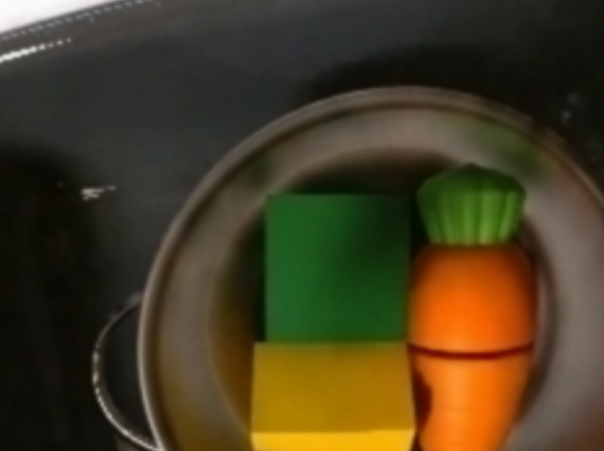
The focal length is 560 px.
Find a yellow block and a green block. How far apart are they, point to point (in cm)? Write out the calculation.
Yellow block: at (361, 434), depth ≈ 12.2 cm
Green block: at (340, 237), depth ≈ 13.9 cm
Difference in the image plane ≈ 4.6 cm
Depth difference = 13.9 - 12.2 = 1.7 cm
Straight-line distance = sqrt(difference in the image plane^2 + depth difference^2) = sqrt(4.6^2 + 1.7^2) = 4.9 cm
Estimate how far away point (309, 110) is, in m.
0.123
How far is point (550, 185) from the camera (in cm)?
13.4
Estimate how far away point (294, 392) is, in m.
0.129
